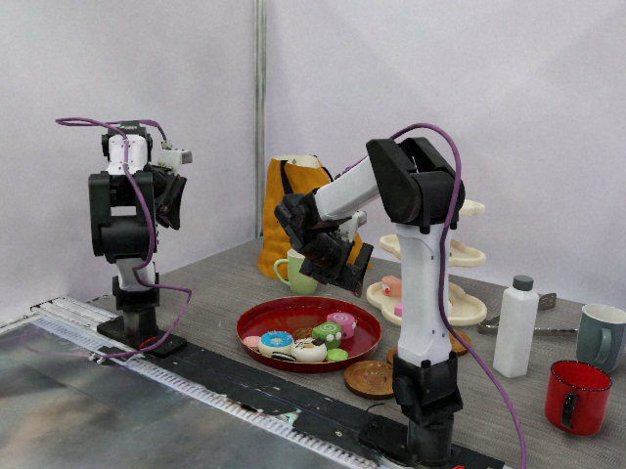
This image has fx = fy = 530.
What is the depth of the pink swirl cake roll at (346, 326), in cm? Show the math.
Actual size ~ 6.3 cm
Opposite edges: (335, 312), (353, 336)
Apparent size = sqrt((353 - 335)**2 + (336 - 312)**2) = 30 px
Distance from the camera = focal length * actual size / apparent size = 530 * 6.3 / 30 = 111.3 cm
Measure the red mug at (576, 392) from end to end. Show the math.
Actual size ~ 12.0 cm
Opposite edges: (567, 432), (584, 362)
Apparent size = sqrt((584 - 567)**2 + (432 - 362)**2) = 72 px
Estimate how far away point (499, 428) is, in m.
0.834
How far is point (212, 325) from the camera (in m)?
1.141
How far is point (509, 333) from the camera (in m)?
0.957
